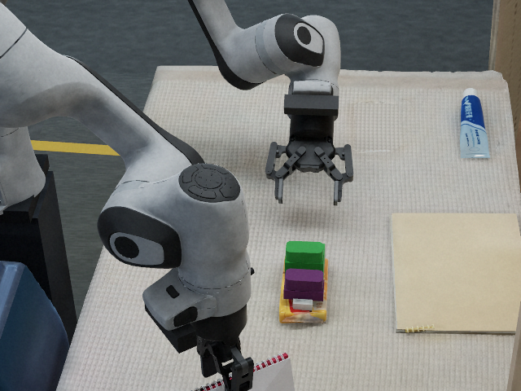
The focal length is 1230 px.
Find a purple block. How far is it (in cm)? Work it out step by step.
Pixel: (304, 284)
Opposite edges: (284, 283), (323, 285)
Size in the image = √((323 − 284)² + (285 − 283)²) = 39 px
Real size ≈ 6.2 cm
Distance = focal length × real size / size in the image = 1230 × 6.2 / 39 = 195.5 cm
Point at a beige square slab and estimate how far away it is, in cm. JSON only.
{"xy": [479, 268], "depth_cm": 202.0}
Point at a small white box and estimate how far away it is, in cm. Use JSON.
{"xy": [305, 306], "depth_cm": 193.3}
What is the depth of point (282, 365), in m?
1.65
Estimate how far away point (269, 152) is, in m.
2.07
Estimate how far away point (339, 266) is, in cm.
205.2
